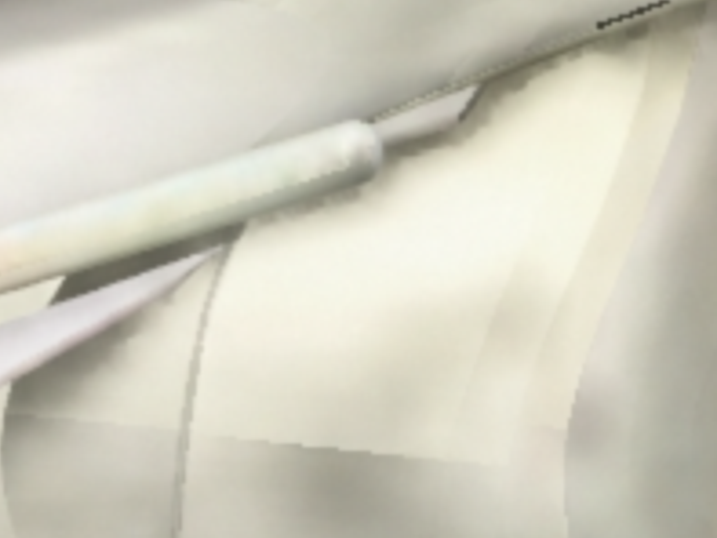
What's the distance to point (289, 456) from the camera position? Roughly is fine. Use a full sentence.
In this image, the depth of point (289, 456) is roughly 0.88 metres.
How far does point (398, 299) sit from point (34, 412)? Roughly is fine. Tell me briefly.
The distance separating point (34, 412) and point (398, 299) is roughly 0.06 metres.
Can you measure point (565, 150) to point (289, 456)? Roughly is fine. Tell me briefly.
The 3D distance between point (565, 150) and point (289, 456) comes to 0.06 metres.
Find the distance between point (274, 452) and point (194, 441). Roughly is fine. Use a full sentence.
In the real scene, point (274, 452) and point (194, 441) are separated by 0.01 metres, point to point.
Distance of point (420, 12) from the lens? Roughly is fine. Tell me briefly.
The camera depth at point (420, 12) is 0.90 metres.
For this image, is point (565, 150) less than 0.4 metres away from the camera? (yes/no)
No.
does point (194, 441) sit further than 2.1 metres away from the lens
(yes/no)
No.
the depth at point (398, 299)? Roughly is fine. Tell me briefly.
The distance from the camera to point (398, 299) is 0.87 metres.
